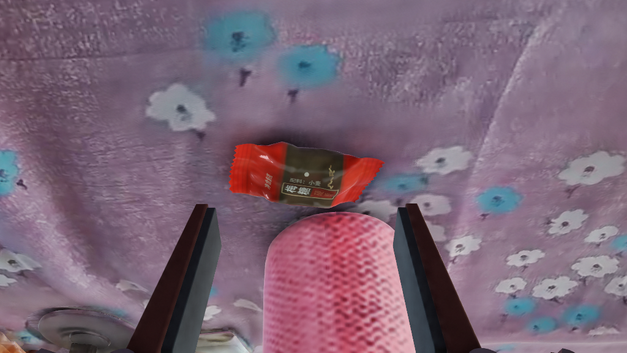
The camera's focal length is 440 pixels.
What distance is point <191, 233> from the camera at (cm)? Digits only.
14.6

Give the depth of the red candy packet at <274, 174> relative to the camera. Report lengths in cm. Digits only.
18.4

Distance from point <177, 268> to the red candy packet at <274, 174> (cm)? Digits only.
6.4

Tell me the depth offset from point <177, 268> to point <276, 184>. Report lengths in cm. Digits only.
5.7

